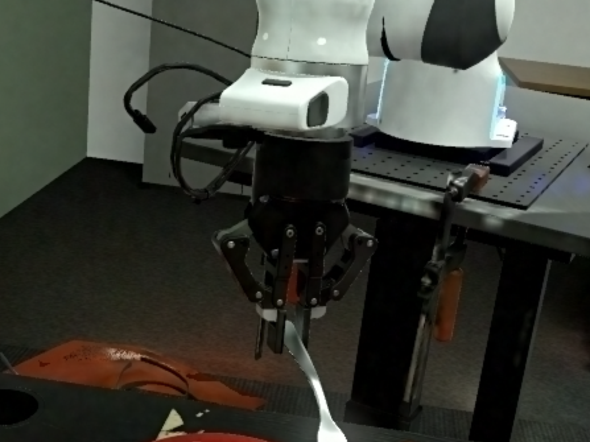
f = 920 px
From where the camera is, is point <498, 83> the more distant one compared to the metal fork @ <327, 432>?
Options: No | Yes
Yes

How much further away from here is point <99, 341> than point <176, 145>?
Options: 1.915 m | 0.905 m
1.915 m

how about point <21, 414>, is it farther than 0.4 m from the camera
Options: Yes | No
Yes

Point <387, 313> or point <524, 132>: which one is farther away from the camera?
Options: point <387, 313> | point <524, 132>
point <524, 132>

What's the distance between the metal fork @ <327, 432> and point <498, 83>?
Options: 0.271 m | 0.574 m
0.574 m

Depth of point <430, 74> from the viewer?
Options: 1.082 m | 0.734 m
1.082 m

